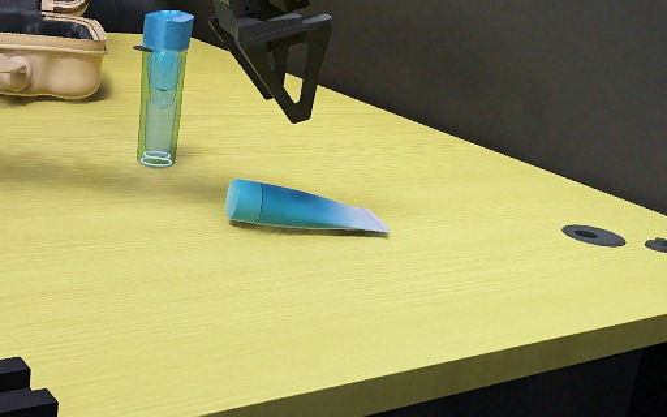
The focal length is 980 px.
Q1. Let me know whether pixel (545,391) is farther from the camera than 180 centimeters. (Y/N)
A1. N

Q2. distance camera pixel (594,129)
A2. 104.0 centimeters

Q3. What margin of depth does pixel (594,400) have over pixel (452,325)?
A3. 45.1 centimeters

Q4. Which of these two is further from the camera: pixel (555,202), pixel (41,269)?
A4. Pixel (555,202)

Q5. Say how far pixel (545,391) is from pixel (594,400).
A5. 7.0 centimeters

